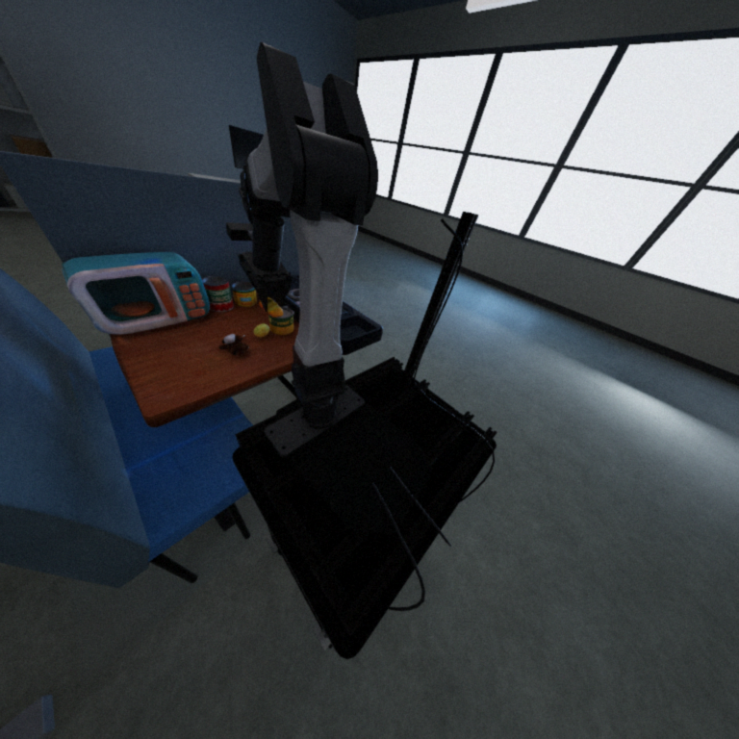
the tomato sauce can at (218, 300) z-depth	27 in.
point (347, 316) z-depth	29 in.
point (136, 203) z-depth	21 in.
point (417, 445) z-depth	18 in.
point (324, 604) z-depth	12 in.
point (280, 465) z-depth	17 in.
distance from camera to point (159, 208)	22 in.
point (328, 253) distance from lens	10 in.
